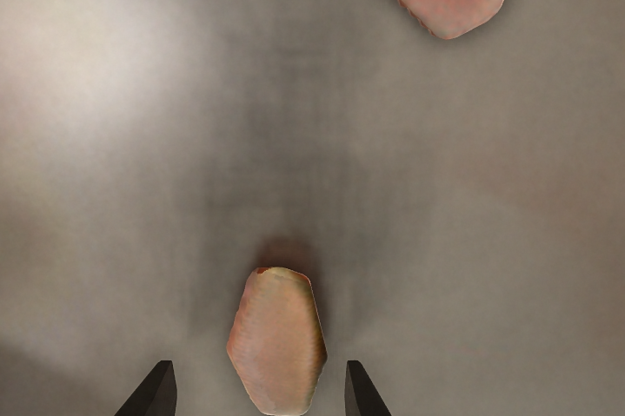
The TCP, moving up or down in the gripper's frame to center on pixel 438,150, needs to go 61 mm up.
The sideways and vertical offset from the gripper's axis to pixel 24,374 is 70 mm left and 13 mm down.
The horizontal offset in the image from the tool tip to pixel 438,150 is 41 mm right.
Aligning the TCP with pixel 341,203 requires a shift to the right.
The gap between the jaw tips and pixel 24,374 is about 72 mm.
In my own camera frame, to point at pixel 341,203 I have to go up.
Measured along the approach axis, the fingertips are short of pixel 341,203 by 10 mm.
